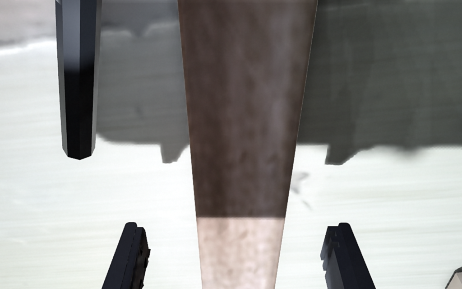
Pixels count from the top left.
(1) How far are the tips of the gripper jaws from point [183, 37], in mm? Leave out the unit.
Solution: 69
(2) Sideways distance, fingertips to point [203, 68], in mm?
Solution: left: 9
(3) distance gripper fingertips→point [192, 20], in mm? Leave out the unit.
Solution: 73
